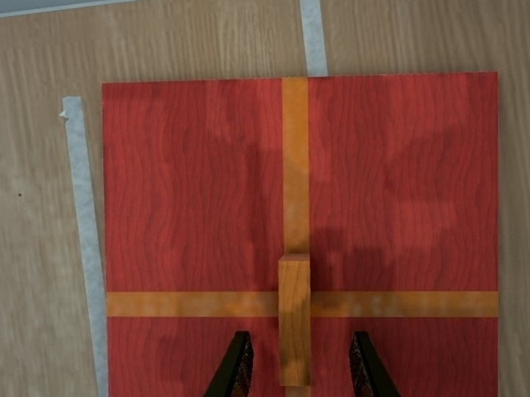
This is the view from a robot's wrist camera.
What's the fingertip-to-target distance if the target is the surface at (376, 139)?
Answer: 11.0 cm
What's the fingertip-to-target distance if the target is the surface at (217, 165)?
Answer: 10.1 cm
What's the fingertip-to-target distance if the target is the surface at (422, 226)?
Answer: 8.7 cm
